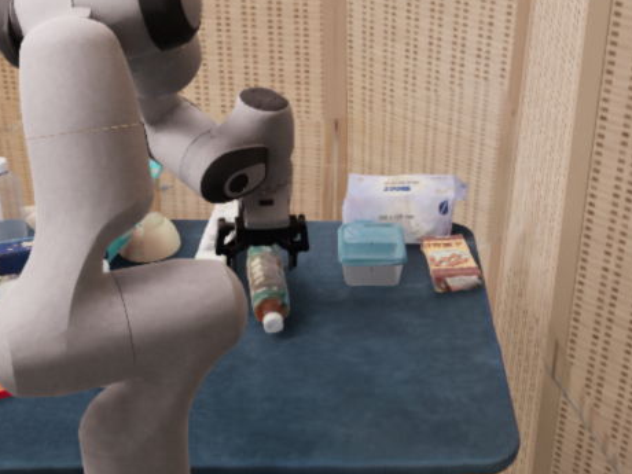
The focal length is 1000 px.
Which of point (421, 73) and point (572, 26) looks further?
point (421, 73)

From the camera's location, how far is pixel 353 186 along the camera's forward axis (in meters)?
1.847

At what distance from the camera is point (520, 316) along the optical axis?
6.550ft

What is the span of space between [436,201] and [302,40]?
727 millimetres

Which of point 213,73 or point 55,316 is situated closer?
point 55,316

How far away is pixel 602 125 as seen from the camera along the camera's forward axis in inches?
58.91

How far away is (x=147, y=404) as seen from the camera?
1019mm

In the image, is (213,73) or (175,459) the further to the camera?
(213,73)

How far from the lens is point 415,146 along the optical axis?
7.491 ft

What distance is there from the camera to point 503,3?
78.86 inches

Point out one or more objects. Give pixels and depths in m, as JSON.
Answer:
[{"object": "tea bottle", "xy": [271, 285], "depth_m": 1.625}, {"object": "clear bottle", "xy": [6, 183], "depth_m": 1.774}, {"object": "brown snack packet", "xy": [451, 261], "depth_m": 1.743}, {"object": "plastic container", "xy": [367, 279], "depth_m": 1.713}]

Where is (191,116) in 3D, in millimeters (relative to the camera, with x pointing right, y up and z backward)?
(-172, 168, -1411)

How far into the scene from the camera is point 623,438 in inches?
65.69

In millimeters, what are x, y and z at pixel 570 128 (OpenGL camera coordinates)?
(403, 172, -1563)

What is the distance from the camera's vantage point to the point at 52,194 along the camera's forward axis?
94.8 cm

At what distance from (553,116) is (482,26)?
0.407 metres

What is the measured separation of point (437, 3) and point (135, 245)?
831mm

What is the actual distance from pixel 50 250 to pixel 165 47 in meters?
0.240
